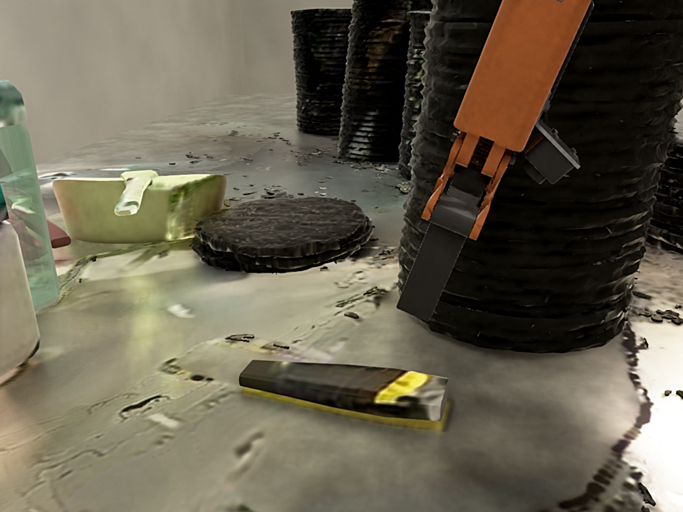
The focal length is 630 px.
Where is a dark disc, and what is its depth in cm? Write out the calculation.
Location: (284, 222)
Opposite edges: (194, 228), (365, 228)
Size in the image = 365 - 194 = 171 px
Actual size ≈ 19.9 cm
Depth = focal length * actual size / size in the image = 630 * 19.9 / 171 = 73.3 cm
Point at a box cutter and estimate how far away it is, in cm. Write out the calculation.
Location: (432, 397)
Opposite edges: (238, 379), (447, 397)
Size in the image = sqrt((447 - 238)^2 + (397 - 379)^2) = 210 px
Actual size ≈ 15.3 cm
Depth = focal length * actual size / size in the image = 630 * 15.3 / 210 = 45.9 cm
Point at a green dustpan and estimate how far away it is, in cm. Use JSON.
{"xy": [132, 212], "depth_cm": 61.0}
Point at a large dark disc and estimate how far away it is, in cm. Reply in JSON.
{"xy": [269, 262], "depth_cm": 68.3}
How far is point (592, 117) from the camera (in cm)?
44.9
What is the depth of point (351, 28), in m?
1.165
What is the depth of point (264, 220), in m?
0.762
